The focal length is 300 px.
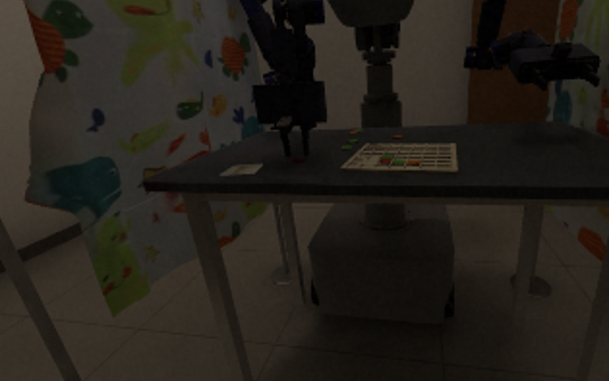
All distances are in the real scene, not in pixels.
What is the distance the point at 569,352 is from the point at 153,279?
130.1 cm

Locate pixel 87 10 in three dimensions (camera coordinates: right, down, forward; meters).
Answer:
(-0.405, -0.354, 0.672)

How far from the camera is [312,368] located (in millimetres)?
1055

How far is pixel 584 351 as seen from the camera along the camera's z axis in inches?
22.13

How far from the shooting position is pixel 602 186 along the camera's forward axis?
37.7 cm

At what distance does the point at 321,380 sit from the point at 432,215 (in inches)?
29.64

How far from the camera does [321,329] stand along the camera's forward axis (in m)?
1.201

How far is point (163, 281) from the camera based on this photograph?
1.716 m

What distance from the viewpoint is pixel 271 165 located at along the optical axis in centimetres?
71.9

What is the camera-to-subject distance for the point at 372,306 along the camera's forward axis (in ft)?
3.654

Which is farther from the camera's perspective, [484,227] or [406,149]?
[484,227]

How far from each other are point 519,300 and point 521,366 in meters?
0.214

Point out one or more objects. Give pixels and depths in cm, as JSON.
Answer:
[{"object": "grid board", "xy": [430, 157], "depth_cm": 60.5}]

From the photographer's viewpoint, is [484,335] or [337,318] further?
[337,318]

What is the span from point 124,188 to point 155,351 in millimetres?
782

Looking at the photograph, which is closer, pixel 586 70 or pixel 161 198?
pixel 586 70

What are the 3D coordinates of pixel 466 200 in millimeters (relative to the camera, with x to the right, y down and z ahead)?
(312, 19, 522)

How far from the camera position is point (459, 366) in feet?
3.065
